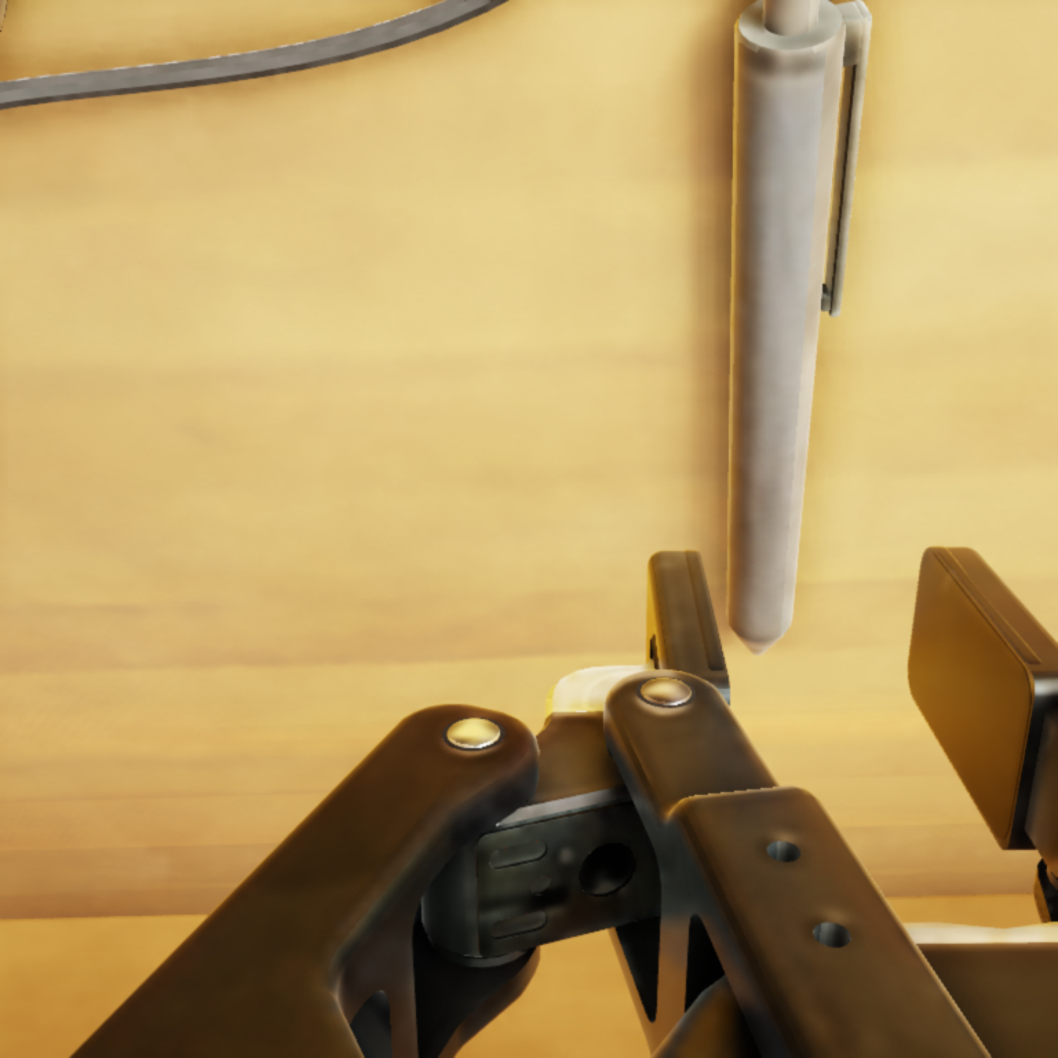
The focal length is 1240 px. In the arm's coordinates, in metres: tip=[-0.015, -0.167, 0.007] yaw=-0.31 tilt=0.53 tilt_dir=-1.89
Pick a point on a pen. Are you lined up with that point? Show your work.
Pen: at (769, 285)
Spot straight below the gripper: (775, 438)
Offset right in the image ~ -0.005 m
Offset up in the image ~ 0.029 m
Image right, in the arm's axes = (cos(yaw), sin(yaw)) = (cos(-0.31), sin(-0.31)) = (0.952, -0.305)
Image up, in the arm's axes = (-sin(yaw), cos(yaw)) = (0.305, 0.952)
Move = offset right * image right + offset up * image up = -0.005 * (0.952, -0.305) + 0.029 * (0.305, 0.952) = (0.004, 0.029) m
Goal = tip + move = (-0.015, -0.167) + (0.004, 0.029) = (-0.011, -0.138) m
Distance to move = sqrt(0.004**2 + 0.029**2) = 0.029 m
Lined up (within 0.02 m)? 0.029 >= 0.02, so no
